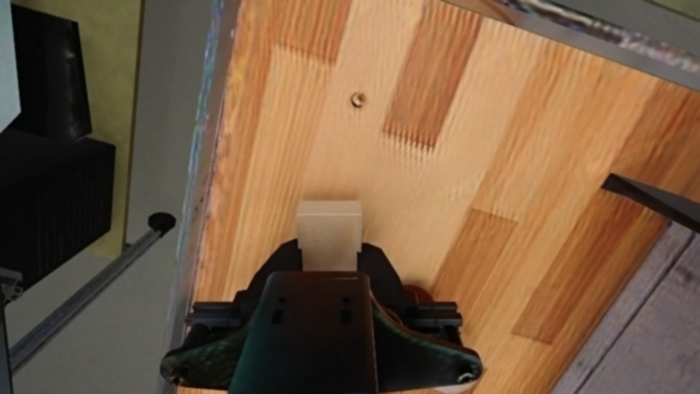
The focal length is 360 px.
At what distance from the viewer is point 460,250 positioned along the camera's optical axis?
0.210m

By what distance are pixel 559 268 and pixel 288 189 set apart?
0.538ft

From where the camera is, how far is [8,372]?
0.215m

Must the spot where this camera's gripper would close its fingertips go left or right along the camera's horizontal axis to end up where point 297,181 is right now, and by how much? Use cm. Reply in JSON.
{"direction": "left", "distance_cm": 1.9}

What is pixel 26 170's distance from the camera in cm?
43.3

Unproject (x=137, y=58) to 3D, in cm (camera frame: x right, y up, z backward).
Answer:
(-30.9, 20.1, -52.5)

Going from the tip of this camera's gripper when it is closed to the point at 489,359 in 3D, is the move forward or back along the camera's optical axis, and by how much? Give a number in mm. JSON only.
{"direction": "forward", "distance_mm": 64}

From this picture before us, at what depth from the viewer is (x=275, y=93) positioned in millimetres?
180

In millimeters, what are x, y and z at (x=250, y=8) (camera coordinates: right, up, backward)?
(-46, 86, -166)

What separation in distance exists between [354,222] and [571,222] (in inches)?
5.08

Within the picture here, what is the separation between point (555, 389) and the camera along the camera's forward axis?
0.246 metres

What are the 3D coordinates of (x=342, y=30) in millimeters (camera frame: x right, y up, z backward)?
(-4, 77, -168)

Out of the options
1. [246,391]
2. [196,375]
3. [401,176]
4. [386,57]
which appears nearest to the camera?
[246,391]

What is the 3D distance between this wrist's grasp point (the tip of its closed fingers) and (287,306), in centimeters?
8.6

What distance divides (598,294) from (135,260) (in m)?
0.701

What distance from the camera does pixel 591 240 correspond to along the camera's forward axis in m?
0.205

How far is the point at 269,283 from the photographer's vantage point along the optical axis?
10.0 cm

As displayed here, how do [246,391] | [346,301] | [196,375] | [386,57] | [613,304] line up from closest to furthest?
[246,391], [346,301], [196,375], [386,57], [613,304]

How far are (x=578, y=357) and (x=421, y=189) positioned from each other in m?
0.159

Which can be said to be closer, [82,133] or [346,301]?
[346,301]

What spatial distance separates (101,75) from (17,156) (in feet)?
0.523

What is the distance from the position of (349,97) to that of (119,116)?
52.1cm

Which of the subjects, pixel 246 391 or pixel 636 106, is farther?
pixel 636 106

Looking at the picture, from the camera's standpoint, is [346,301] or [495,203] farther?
[495,203]

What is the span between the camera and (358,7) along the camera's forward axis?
6.48 inches

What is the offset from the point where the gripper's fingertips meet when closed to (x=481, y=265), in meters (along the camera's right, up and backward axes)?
(0.087, -0.010, -0.038)

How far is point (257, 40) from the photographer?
0.560 ft
